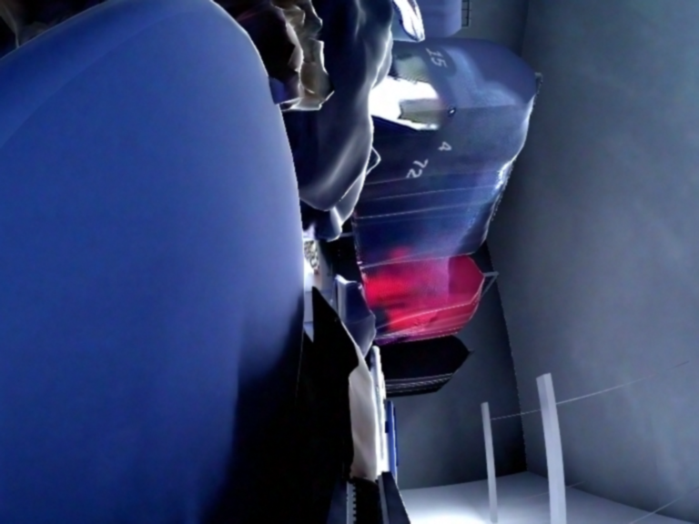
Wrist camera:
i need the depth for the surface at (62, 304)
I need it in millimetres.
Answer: The camera is 62 millimetres from the surface at (62, 304).
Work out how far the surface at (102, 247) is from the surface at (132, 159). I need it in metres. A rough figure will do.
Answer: About 0.03 metres apart.
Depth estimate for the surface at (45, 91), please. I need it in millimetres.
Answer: Its depth is about 53 millimetres.
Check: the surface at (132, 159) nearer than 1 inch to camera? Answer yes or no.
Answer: No
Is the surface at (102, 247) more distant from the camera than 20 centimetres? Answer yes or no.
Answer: No
